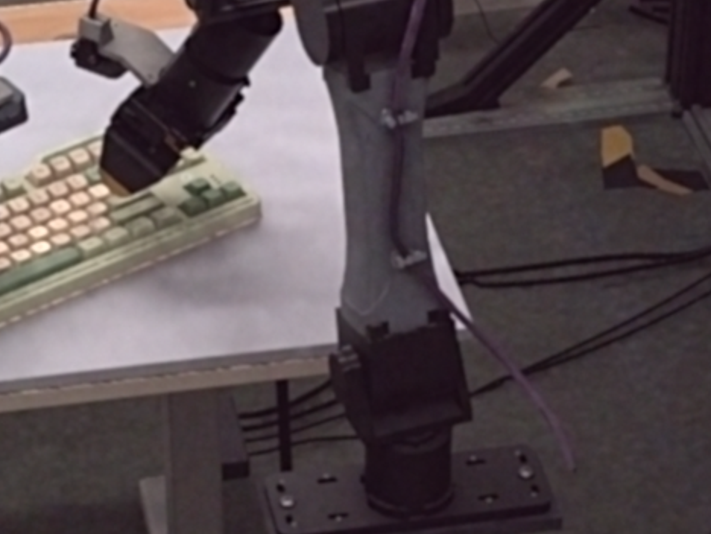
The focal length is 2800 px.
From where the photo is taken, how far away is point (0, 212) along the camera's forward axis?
228.2cm

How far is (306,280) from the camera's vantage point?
7.431 feet

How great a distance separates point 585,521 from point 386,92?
121.6cm

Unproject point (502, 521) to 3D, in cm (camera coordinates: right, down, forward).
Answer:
(10.5, 18.2, 201.8)

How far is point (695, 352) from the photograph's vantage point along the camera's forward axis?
3.245m

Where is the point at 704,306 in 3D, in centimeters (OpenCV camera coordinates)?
(40.8, 4.6, 331.8)

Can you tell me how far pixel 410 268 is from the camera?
75.99 inches

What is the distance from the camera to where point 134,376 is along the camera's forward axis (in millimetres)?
2179

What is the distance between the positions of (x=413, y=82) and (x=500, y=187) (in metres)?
1.650

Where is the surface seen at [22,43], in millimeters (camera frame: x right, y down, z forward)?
(-309, -208, 2594)

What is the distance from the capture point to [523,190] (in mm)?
3515

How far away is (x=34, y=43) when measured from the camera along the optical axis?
102.11 inches

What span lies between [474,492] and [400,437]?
88 millimetres

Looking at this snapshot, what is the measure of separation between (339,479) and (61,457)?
109.2 centimetres

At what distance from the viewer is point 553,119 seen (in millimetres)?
3616

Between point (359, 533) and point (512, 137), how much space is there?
1.663 meters

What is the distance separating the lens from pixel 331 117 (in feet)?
8.086
